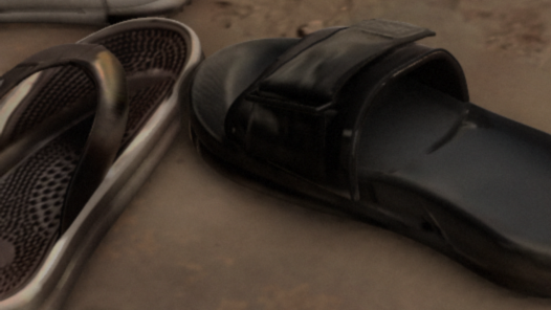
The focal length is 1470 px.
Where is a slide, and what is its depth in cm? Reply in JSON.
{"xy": [387, 147], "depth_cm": 84.7}
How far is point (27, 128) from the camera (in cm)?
88.5
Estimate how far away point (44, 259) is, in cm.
77.8
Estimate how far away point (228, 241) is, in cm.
82.8
